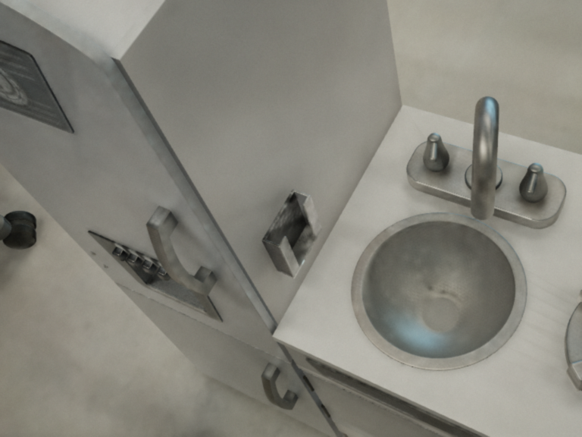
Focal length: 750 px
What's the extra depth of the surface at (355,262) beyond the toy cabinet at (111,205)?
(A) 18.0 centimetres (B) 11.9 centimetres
B
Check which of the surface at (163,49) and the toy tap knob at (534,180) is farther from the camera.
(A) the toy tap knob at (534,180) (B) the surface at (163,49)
A
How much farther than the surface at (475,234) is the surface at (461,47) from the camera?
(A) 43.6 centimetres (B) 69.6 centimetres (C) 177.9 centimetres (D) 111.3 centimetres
B
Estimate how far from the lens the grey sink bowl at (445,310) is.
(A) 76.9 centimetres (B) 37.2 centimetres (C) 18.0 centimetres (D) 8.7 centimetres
A
